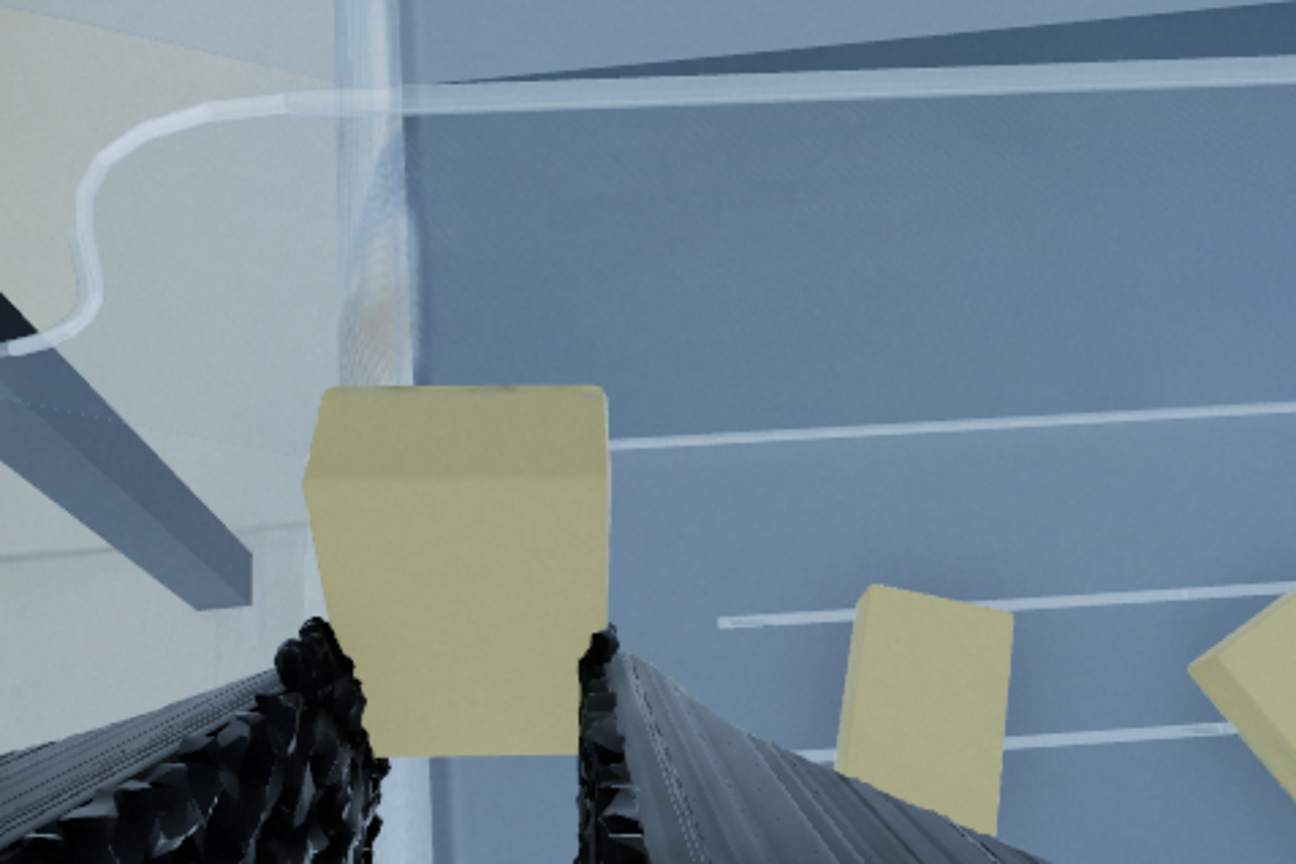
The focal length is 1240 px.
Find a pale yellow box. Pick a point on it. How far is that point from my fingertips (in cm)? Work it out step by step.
Where the fingertips would meet: pixel (479, 720), depth ~ 10.2 cm
Pale yellow box: pixel (512, 476), depth ~ 8.3 cm
Ahead = object depth - fingertip depth = 8.3 - 10.2 = -1.9 cm
Right of the fingertips ~ 0.4 cm
Down from the fingertips ~ -2.1 cm
Distance = sqrt(ahead**2 + right**2 + down**2) = sqrt((-1.9)**2 + 0.4**2 + (-2.1)**2) = 2.9 cm
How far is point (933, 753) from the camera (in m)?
0.17
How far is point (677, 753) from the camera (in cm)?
6.0
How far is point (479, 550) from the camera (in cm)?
8.6
